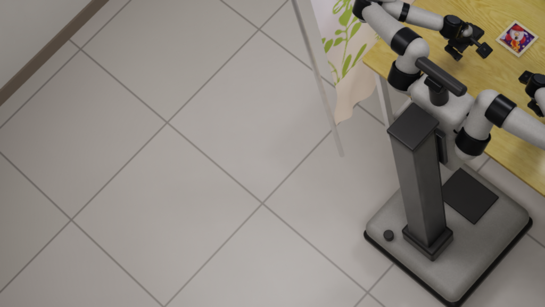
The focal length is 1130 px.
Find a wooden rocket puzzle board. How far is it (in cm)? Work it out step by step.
Position in the image: (521, 25)
Opposite edges: (506, 49), (527, 28)
Size in the image = sqrt((527 - 506)**2 + (49 - 28)**2) = 30 px
Real size ~ 11.1 cm
Distance = focal length * real size / size in the image = 1130 * 11.1 / 30 = 418.1 cm
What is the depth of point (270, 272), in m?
4.660
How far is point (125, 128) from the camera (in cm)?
505.3
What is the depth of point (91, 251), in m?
4.842
